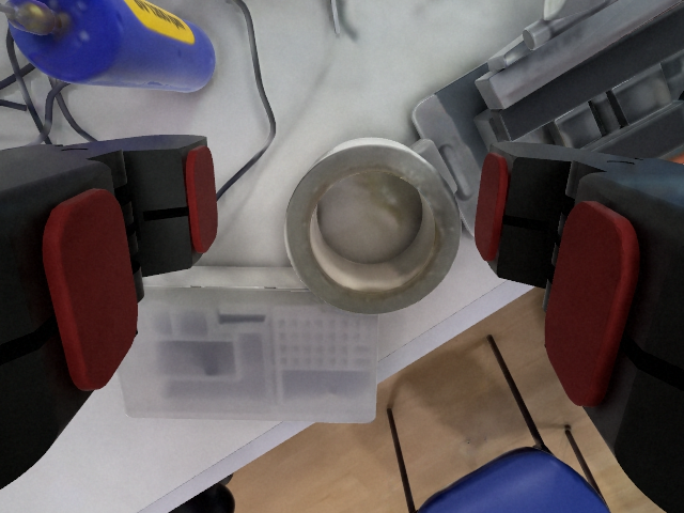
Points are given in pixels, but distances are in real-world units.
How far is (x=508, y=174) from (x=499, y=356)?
1226mm

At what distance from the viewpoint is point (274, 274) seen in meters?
0.31

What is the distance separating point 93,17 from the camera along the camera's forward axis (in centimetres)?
15.1

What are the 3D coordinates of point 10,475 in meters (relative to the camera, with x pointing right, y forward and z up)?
(-0.049, 0.064, -0.032)

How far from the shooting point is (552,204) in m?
0.12

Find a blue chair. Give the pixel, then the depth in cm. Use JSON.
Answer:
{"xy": [508, 484], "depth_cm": 99.3}

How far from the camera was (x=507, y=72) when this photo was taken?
0.679 ft

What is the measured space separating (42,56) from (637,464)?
205 mm

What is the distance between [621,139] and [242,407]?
0.29 meters

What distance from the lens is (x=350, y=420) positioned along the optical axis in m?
0.31

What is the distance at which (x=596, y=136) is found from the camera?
0.745ft

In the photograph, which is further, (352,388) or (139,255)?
(352,388)

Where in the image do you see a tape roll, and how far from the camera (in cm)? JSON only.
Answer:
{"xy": [444, 232], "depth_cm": 25.3}

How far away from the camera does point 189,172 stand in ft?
0.43

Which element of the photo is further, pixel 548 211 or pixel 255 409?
pixel 255 409

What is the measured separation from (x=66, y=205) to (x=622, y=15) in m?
0.24

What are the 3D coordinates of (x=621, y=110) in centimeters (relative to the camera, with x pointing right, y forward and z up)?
(14.4, 22.3, 7.5)

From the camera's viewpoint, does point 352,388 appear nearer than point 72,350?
No

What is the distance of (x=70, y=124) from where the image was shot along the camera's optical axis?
0.932ft
